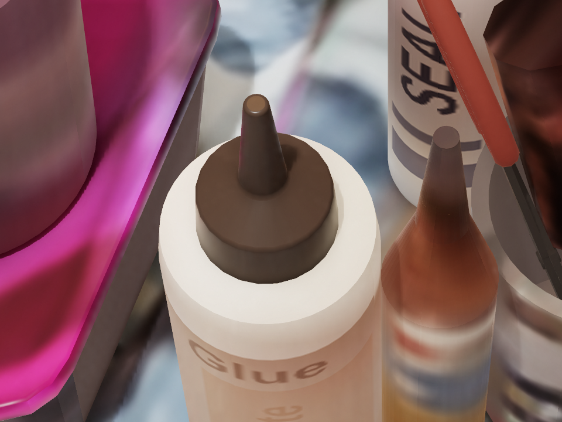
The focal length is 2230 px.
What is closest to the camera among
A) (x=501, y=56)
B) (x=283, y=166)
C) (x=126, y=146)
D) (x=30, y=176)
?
(x=283, y=166)

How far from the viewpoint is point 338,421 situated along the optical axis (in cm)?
60.8

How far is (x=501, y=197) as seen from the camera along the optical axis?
2.208 feet

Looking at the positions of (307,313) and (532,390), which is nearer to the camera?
(307,313)

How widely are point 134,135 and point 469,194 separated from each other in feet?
0.404

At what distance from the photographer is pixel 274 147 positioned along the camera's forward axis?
1.708 ft

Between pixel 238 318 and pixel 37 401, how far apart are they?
0.440 ft

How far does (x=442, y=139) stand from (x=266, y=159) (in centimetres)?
4.8

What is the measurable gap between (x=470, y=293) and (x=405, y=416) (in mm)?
77

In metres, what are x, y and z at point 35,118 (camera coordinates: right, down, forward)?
(-0.069, -0.026, 0.629)

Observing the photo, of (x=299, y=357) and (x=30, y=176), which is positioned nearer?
(x=299, y=357)

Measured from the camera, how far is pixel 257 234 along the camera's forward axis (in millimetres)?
535

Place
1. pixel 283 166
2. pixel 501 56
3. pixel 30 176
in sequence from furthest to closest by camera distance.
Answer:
pixel 30 176 → pixel 501 56 → pixel 283 166

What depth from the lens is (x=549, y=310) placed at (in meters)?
0.622

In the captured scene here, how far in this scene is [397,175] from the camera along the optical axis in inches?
30.21

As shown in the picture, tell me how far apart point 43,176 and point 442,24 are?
13.5cm

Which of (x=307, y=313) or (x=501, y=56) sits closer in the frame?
(x=307, y=313)

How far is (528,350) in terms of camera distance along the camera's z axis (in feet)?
2.146

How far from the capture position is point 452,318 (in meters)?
0.597

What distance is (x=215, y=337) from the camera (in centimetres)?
55.9

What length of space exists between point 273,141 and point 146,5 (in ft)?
0.713

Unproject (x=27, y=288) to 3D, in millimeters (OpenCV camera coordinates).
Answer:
(-77, 24, 677)

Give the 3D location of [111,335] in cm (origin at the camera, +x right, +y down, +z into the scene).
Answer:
(-5.6, 4.1, 73.4)
